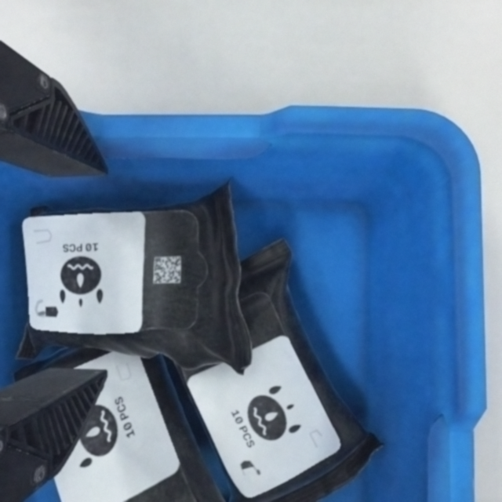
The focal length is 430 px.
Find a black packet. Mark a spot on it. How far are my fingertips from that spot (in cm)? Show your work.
Where the fingertips would meet: pixel (93, 271), depth ≈ 19.2 cm
Black packet: pixel (142, 284), depth ≈ 18.9 cm
Ahead = object depth − fingertip depth = 18.9 − 19.2 = -0.3 cm
Right of the fingertips ≈ 2.2 cm
Down from the fingertips ≈ 0.5 cm
Distance = √(ahead² + right² + down²) = √((-0.3)² + 2.2² + 0.5²) = 2.3 cm
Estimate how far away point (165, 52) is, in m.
0.251
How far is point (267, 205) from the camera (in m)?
0.243
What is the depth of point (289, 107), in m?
0.168
